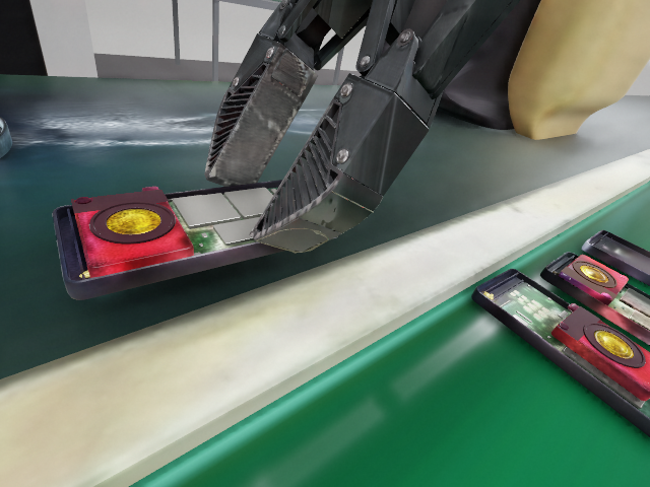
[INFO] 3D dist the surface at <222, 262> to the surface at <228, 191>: 5.3cm.
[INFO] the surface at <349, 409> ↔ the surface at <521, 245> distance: 19.7cm.
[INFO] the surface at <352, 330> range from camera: 16.8cm.
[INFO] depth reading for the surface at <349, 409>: 14.7cm.
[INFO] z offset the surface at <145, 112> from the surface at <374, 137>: 24.1cm.
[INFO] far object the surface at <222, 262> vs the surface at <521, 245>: The surface at <521, 245>.
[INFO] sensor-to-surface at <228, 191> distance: 17.9cm.
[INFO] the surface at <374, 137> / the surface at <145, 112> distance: 32.5cm.
